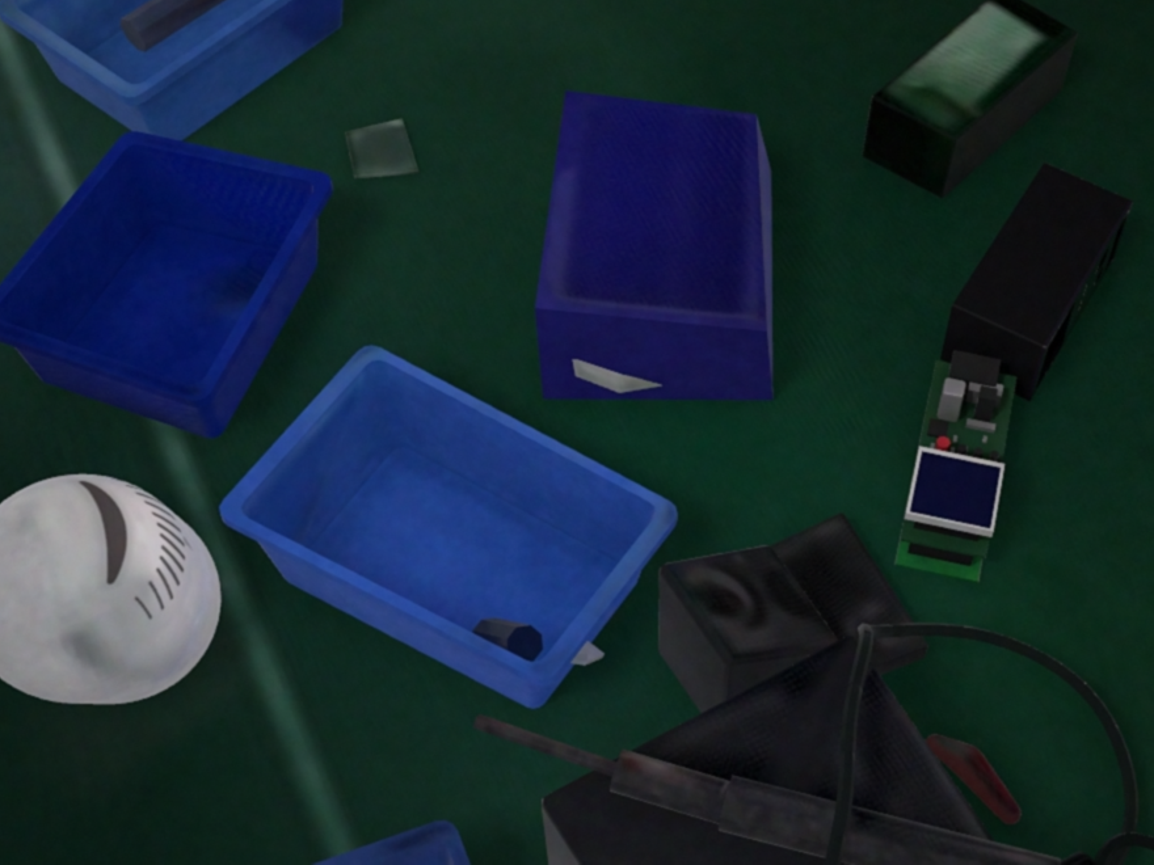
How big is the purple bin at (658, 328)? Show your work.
True size ≈ 13.1 cm
Edge pixels: (653, 101), (653, 399)
Size in the image = 399 - 101 = 298 px
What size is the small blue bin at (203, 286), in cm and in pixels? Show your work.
True size ≈ 11.8 cm
Edge pixels: (86, 396), (225, 150)
Size in the image = √((225 - 86)² + (396 - 150)²) = 283 px
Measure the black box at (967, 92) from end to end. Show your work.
True size ≈ 11.0 cm
Edge pixels: (884, 168), (1051, 17)
Size in the image = √((1051 - 884)² + (168 - 17)²) = 225 px
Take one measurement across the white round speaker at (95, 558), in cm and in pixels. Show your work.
True size ≈ 8.0 cm
Edge pixels: (95, 474), (95, 703)
Size in the image = 703 - 474 = 229 px
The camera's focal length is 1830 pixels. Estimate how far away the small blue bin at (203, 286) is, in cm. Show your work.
Distance = focal length × true size / size in the image = 1830 × 11.8 / 283 = 76.3 cm
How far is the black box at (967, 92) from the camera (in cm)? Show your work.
Distance = focal length × true size / size in the image = 1830 × 11.0 / 225 = 89.5 cm
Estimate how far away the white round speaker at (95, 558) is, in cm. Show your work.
Distance = focal length × true size / size in the image = 1830 × 8.0 / 229 = 63.9 cm
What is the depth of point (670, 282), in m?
0.74
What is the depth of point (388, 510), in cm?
73.4
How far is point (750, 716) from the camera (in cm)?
60.6
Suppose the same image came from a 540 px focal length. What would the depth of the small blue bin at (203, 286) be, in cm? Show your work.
Distance = focal length × true size / size in the image = 540 × 11.8 / 283 = 22.5 cm
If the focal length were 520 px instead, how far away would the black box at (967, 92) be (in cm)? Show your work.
Distance = focal length × true size / size in the image = 520 × 11.0 / 225 = 25.4 cm
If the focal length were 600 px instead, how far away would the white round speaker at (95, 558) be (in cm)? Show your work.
Distance = focal length × true size / size in the image = 600 × 8.0 / 229 = 21.0 cm
